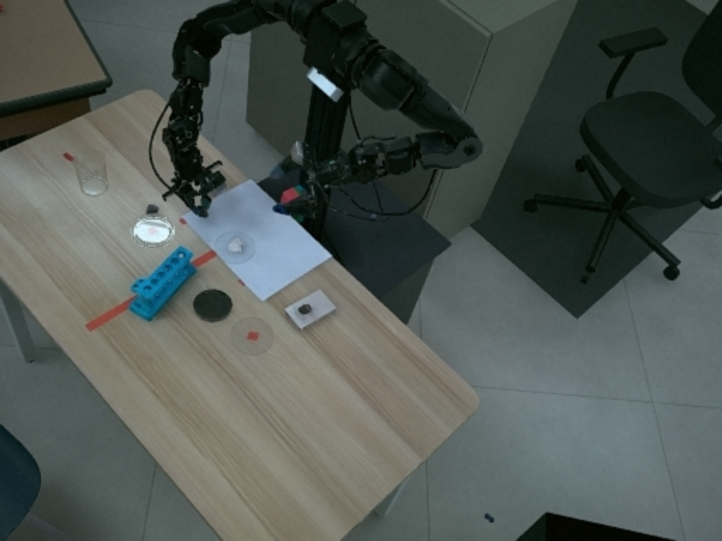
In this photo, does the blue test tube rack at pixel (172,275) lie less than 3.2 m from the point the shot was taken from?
yes
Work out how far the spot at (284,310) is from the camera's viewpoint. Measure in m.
1.70
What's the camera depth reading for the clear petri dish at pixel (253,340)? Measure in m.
1.64
